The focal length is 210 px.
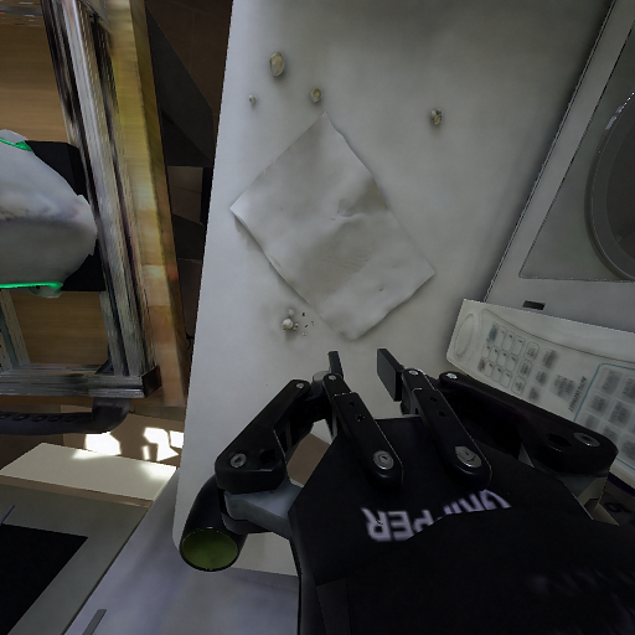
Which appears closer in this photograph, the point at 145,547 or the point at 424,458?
the point at 424,458

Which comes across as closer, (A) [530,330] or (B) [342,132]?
(A) [530,330]

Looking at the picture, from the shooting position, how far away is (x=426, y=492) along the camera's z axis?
0.06 meters

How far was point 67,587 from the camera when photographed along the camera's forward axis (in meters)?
0.77

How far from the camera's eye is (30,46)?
259mm

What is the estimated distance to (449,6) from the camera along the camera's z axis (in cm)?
26.0

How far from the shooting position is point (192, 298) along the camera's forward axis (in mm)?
1080

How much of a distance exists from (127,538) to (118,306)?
130.0 centimetres

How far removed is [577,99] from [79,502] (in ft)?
6.52

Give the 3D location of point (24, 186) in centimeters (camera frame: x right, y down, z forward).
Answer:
(-29.0, -12.9, 20.9)

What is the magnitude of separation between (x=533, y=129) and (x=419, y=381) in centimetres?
42.1

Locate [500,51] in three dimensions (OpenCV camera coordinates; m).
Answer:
(0.234, -0.341, 0.271)

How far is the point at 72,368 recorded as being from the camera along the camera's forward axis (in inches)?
13.39

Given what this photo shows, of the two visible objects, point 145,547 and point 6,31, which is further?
point 145,547

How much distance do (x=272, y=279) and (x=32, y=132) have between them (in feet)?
1.18

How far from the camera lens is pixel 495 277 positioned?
31.8 cm

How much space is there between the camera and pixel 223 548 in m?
0.34
